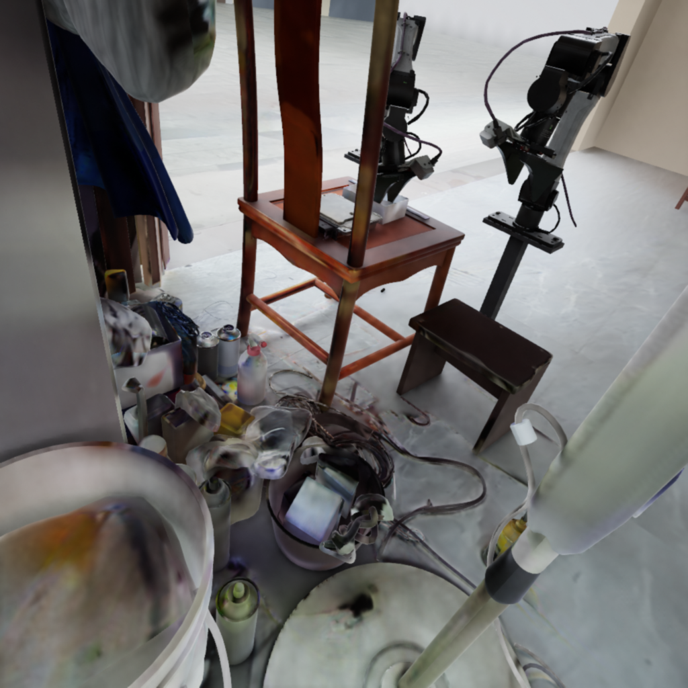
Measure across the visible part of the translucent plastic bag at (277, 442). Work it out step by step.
Physical size: about 10.9 cm
Edge pixels: (245, 436), (297, 446)
Size in the image = sqrt((297 - 245)^2 + (446 - 436)^2) = 53 px
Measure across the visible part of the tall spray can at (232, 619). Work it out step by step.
Physical size: about 6.2 cm
Edge pixels: (216, 618), (256, 622)
Size in the image = sqrt((256 - 216)^2 + (622 - 618)^2) = 40 px
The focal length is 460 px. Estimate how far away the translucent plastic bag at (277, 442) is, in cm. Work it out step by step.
Depth = focal length * physical size / size in the image = 460 * 10.9 / 53 = 94.6 cm
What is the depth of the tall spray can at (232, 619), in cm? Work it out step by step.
Depth = focal length * physical size / size in the image = 460 * 6.2 / 40 = 71.3 cm
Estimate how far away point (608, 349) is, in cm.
170.6
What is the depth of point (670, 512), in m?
1.148
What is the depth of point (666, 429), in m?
0.319
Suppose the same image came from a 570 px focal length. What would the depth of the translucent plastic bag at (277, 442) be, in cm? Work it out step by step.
Depth = focal length * physical size / size in the image = 570 * 10.9 / 53 = 117.2 cm
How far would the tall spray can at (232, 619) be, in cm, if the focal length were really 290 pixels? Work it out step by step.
Depth = focal length * physical size / size in the image = 290 * 6.2 / 40 = 45.0 cm
